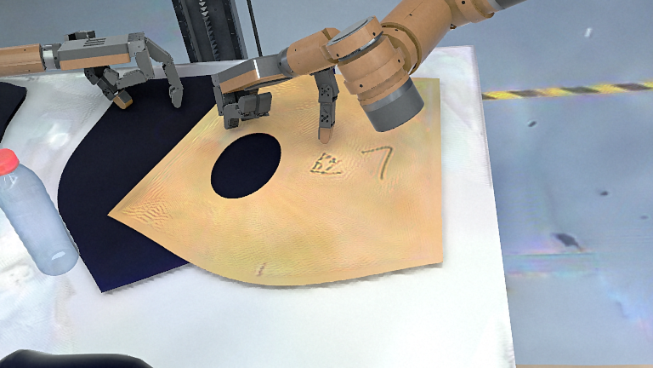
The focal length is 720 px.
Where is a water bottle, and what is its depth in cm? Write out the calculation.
Pixel: (25, 189)
Edges: (17, 234), (56, 209)
Span in pixels = √((56 - 17)² + (234 - 209)²) = 46 px
Real span ≈ 6.5 cm
Distance from the camera = focal length × real span / span in pixels = 720 × 6.5 / 46 = 101.7 cm
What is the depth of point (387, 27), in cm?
102.4
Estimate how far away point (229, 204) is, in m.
1.185
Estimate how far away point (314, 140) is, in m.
1.276
